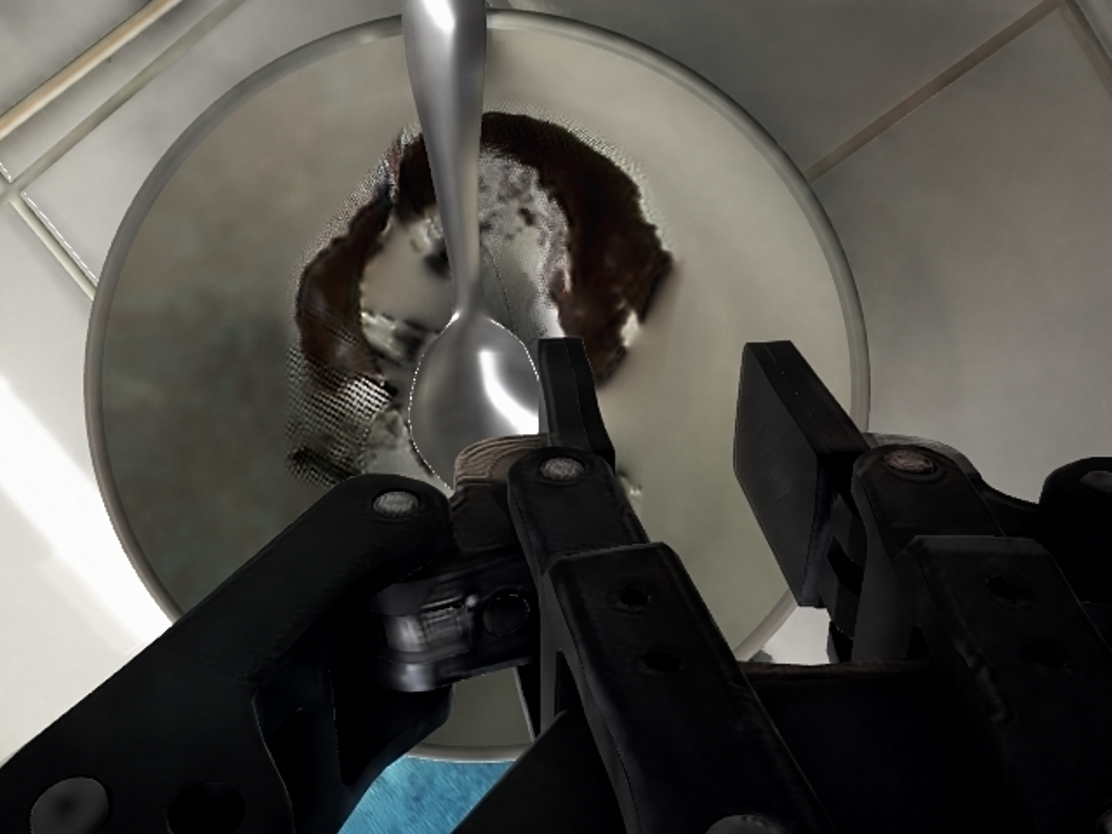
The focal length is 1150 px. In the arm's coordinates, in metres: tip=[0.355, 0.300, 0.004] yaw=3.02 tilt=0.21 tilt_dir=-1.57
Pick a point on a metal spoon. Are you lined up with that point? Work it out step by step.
Metal spoon: at (482, 376)
Going straight down, the gripper lands at: (597, 301)
Error right in the image ≈ -0.027 m
Error up in the image ≈ -0.015 m
Image right, in the arm's axes = (cos(yaw), sin(yaw)) = (cos(3.02), sin(3.02)) = (-0.993, 0.121)
Image up, in the arm's axes = (-sin(yaw), cos(yaw)) = (-0.121, -0.993)
Move = error right * image right + error up * image up = -0.027 * (-0.993, 0.121) + (-0.015) * (-0.121, -0.993) = (0.029, 0.012) m
New position = tip + move = (0.355, 0.300) + (0.029, 0.012) = (0.384, 0.312) m
Length of the move = sqrt(0.029^2 + 0.012^2) = 0.031 m
Lined up (within 0.02 m)? 0.031 >= 0.02, so no
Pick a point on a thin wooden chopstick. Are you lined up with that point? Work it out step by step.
Thin wooden chopstick: at (13, 115)
Going straight down, the gripper lands at: (597, 301)
Error right in the image ≈ -0.133 m
Error up in the image ≈ 0.046 m
Image right, in the arm's axes = (cos(yaw), sin(yaw)) = (cos(3.02), sin(3.02)) = (-0.993, 0.121)
Image up, in the arm's axes = (-sin(yaw), cos(yaw)) = (-0.121, -0.993)
Move = error right * image right + error up * image up = -0.133 * (-0.993, 0.121) + 0.046 * (-0.121, -0.993) = (0.127, -0.062) m
New position = tip + move = (0.355, 0.300) + (0.127, -0.062) = (0.482, 0.238) m
Length of the move = sqrt(0.127^2 + (-0.062)^2) = 0.141 m
Lined up (within 0.02 m)? 0.141 >= 0.02, so no
